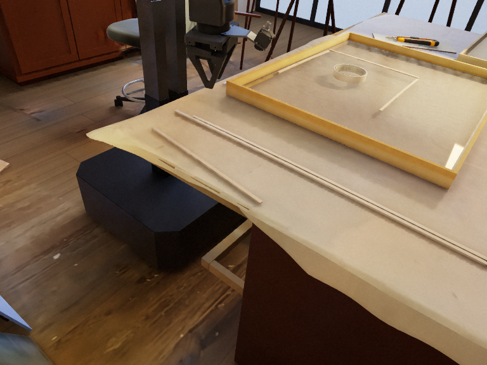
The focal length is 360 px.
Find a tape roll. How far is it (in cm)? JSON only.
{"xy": [354, 68], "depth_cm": 89.6}
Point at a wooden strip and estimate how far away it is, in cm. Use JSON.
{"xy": [236, 184], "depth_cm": 52.0}
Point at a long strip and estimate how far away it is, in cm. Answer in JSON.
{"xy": [330, 186], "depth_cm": 53.6}
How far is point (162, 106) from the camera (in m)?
0.700
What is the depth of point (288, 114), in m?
0.686
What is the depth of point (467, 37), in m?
1.319
